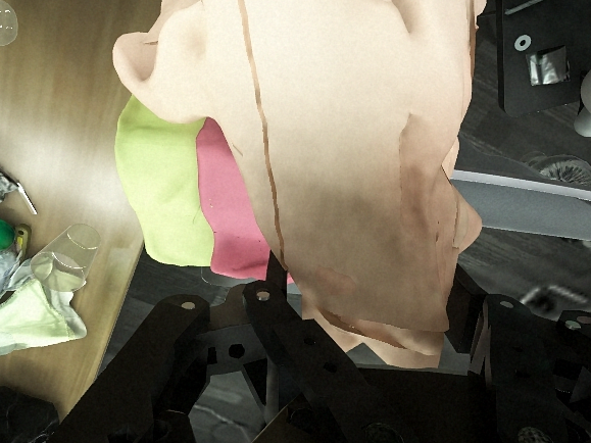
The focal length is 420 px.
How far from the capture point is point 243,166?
0.405ft

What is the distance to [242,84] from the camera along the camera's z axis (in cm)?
12.0

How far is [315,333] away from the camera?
94mm

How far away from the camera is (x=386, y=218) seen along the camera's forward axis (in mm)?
115

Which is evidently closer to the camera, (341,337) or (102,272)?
(341,337)

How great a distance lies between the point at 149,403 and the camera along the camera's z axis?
8.1 cm

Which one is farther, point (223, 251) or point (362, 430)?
point (223, 251)

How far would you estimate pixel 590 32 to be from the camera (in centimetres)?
53.9

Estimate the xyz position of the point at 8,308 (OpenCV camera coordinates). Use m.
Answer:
(-0.552, 0.168, 0.799)

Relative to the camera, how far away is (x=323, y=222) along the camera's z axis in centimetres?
11.5

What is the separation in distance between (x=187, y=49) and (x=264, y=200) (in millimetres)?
56

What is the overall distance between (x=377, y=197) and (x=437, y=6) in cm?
6.0

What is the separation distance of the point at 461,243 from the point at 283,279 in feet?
0.21

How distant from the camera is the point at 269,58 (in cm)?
11.7

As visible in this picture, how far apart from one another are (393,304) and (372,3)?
8.6 centimetres

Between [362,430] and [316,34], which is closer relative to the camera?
[362,430]

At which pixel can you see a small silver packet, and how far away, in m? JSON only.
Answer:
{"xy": [558, 67], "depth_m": 0.560}

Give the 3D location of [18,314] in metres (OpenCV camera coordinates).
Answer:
(-0.535, 0.181, 0.804)
